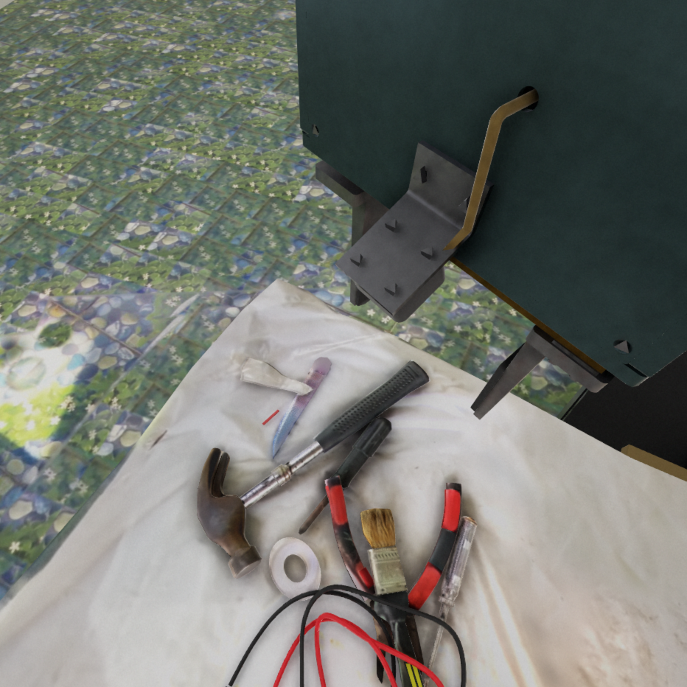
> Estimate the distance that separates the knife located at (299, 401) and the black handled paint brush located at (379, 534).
15.1 cm
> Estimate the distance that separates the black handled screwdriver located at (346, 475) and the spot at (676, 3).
36.3 cm
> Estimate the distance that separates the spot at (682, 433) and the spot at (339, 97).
88.0 cm
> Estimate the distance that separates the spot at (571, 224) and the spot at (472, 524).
32.6 cm
